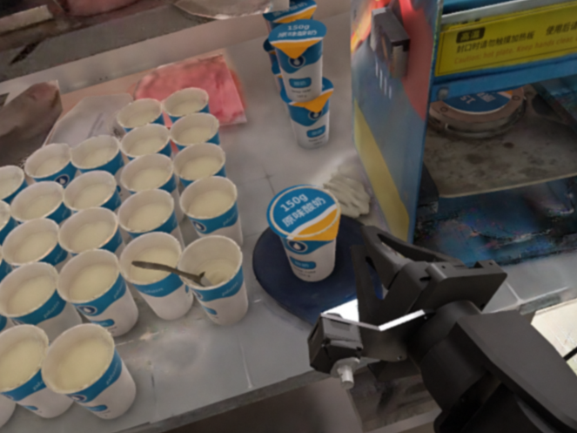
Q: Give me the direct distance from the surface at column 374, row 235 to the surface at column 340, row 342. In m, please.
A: ~0.128 metres.
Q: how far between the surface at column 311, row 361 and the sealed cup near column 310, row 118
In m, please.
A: ~0.461 metres.
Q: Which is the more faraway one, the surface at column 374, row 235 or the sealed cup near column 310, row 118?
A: The sealed cup near column 310, row 118.
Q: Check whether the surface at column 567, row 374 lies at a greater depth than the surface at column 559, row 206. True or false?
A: False.
